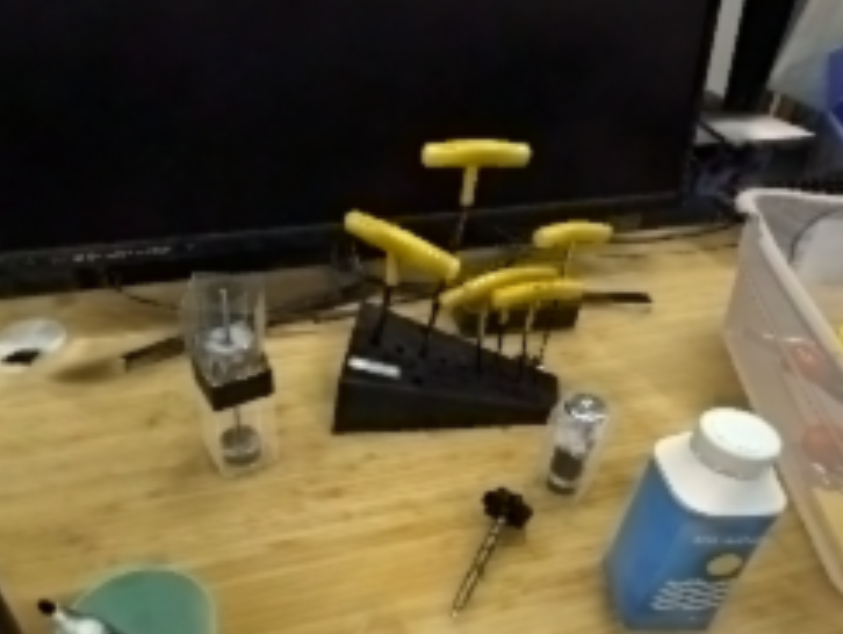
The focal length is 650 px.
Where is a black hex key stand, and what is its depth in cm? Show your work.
Pixel: (430, 395)
Opposite edges: (341, 365), (539, 424)
Size in the image = √((539 - 341)² + (424 - 365)²) = 207 px
Real size ≈ 17.8 cm
Distance from the camera = focal length × real size / size in the image = 650 × 17.8 / 207 = 55.9 cm
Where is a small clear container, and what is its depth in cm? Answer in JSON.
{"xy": [576, 437], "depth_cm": 45.5}
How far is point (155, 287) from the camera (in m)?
0.723
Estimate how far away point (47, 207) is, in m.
0.578
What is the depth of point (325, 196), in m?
0.637
